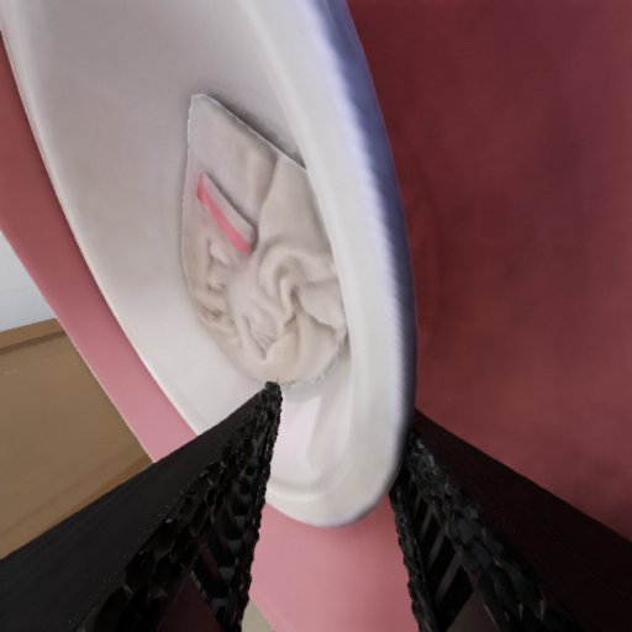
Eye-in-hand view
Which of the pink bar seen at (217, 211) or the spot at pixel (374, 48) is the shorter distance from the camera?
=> The spot at pixel (374, 48)
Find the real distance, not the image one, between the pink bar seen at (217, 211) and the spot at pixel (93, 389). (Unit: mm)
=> 1342 millimeters
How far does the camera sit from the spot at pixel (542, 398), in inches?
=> 2.3 inches
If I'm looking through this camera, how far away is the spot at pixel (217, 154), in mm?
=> 157 millimeters
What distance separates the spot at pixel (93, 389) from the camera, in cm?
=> 97.4 centimeters
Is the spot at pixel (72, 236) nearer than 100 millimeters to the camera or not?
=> No
